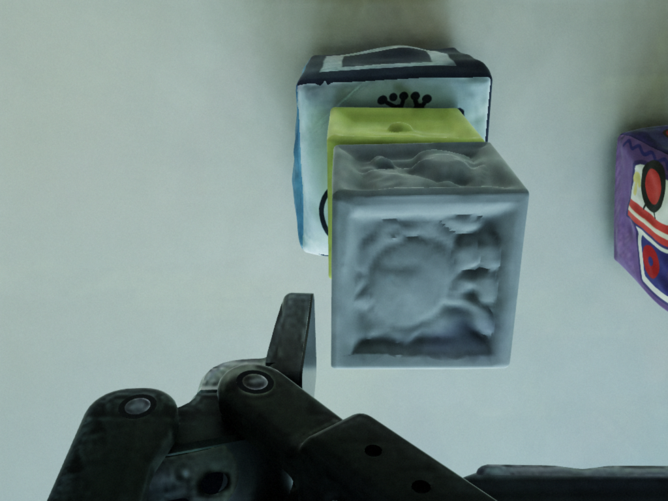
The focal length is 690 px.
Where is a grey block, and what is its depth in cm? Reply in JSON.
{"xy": [461, 278], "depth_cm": 19.8}
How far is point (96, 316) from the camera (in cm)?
41.8
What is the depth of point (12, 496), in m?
0.472
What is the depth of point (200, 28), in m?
0.353
